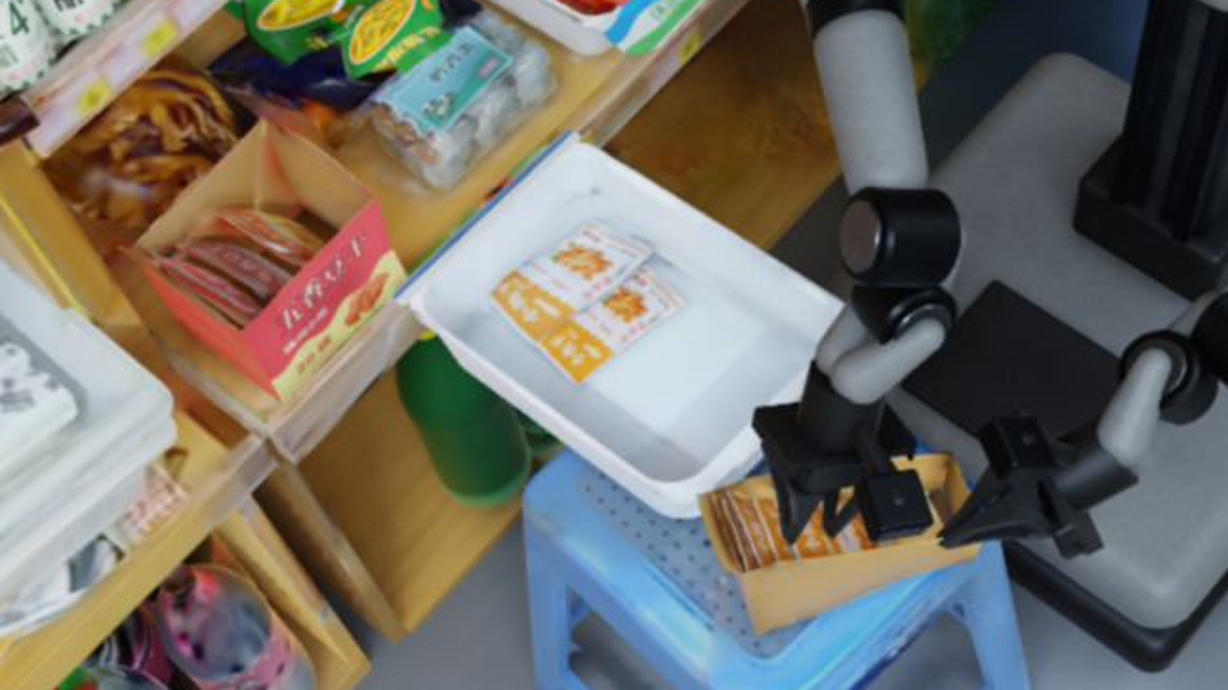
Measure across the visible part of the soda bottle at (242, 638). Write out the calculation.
True size: about 9.6 cm
Edges: (196, 682), (272, 610)
Size in pixels = sqrt((272 - 196)^2 + (682 - 610)^2) = 105 px
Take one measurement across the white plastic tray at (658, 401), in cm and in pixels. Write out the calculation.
True size: about 21.9 cm
Edges: (540, 424), (698, 211)
Size in pixels = sqrt((698 - 540)^2 + (424 - 211)^2) = 265 px
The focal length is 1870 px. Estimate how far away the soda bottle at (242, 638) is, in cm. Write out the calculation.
Depth = focal length * true size / size in pixels = 1870 * 9.6 / 105 = 171.0 cm
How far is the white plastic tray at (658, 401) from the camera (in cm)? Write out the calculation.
Depth = focal length * true size / size in pixels = 1870 * 21.9 / 265 = 154.5 cm
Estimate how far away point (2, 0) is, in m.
1.232
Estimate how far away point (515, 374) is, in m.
1.566
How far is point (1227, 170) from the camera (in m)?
1.642
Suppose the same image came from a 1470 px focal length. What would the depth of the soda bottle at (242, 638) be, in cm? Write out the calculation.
Depth = focal length * true size / size in pixels = 1470 * 9.6 / 105 = 134.4 cm
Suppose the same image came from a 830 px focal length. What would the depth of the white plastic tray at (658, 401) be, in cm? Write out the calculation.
Depth = focal length * true size / size in pixels = 830 * 21.9 / 265 = 68.6 cm
